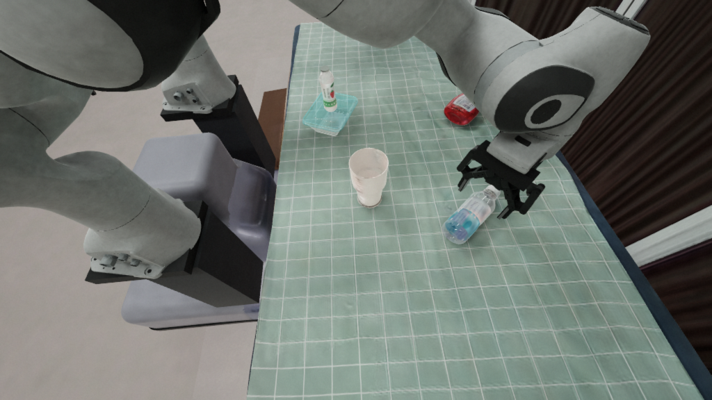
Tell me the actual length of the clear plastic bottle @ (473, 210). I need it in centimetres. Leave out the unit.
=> 14.1
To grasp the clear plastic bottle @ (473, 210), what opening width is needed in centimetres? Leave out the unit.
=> 5.2
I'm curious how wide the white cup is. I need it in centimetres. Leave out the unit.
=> 7.1
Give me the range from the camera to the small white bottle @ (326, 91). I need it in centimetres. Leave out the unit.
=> 68.1
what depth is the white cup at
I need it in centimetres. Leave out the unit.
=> 52.8
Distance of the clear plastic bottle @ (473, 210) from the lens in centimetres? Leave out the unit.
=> 54.9
